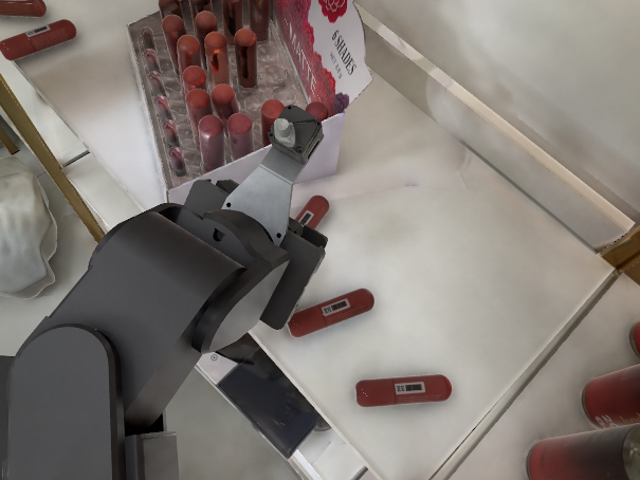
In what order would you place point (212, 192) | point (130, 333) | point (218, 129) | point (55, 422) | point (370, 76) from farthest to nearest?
1. point (218, 129)
2. point (370, 76)
3. point (212, 192)
4. point (130, 333)
5. point (55, 422)

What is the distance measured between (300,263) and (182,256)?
3.98 inches

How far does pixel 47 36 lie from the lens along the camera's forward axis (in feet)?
1.741

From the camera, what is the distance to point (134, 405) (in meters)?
0.220

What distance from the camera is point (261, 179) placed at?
32.0 centimetres

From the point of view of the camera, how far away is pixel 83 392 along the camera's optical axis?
205 mm

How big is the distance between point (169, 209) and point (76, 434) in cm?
12.8

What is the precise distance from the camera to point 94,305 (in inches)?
9.01

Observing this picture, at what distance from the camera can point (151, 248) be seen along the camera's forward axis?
24.0 cm

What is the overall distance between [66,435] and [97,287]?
0.065 metres

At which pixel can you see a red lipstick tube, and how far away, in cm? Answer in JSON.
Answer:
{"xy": [438, 384], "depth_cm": 39.9}

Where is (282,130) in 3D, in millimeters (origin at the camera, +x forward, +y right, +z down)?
(287, -21, -63)

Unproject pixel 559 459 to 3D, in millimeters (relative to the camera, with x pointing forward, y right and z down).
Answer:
(351, 169, 155)

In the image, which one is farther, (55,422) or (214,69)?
(214,69)

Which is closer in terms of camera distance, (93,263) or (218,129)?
(93,263)

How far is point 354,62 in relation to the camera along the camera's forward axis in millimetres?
410

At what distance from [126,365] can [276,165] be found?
0.153 m

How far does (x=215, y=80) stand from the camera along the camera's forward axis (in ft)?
1.639
